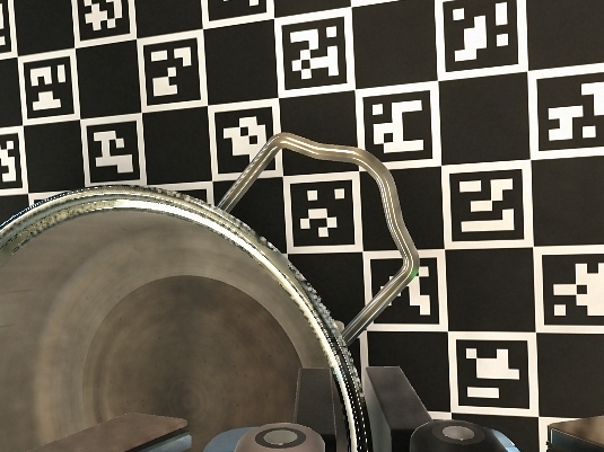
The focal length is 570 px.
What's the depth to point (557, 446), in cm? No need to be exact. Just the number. 7
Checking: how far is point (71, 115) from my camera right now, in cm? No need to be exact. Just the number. 17
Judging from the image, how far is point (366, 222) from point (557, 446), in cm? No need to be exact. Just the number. 8
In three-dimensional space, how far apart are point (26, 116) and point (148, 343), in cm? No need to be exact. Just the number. 8
